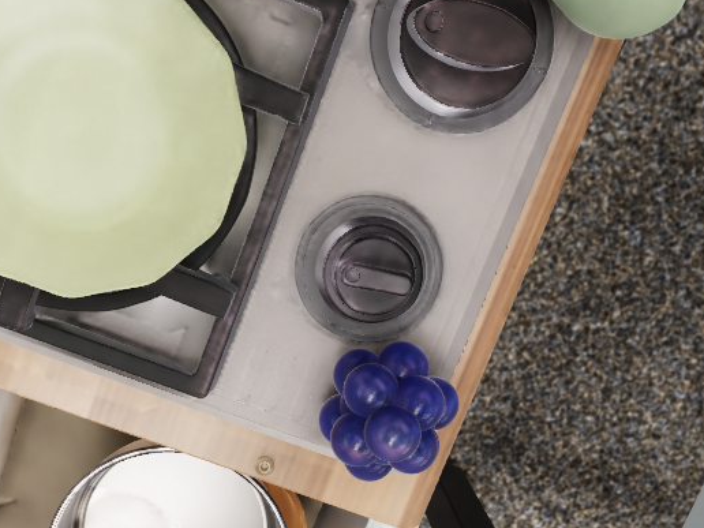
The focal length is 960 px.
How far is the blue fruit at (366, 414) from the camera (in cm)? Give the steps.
True span ~ 4.7 cm
Edge pixels: (317, 423), (458, 398)
Apparent span = sqrt((458 - 317)**2 + (423 - 398)**2) = 143 px
Distance = focal length * true span / apparent span = 960 * 4.7 / 143 = 31.6 cm
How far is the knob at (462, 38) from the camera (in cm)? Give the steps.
True span ~ 4.6 cm
Edge pixels: (387, 38), (537, 38)
Apparent span = 537 - 387 = 150 px
Distance = focal length * true span / apparent span = 960 * 4.6 / 150 = 29.4 cm
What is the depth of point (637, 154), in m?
0.855
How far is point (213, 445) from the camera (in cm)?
34.4
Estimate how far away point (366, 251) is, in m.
0.305
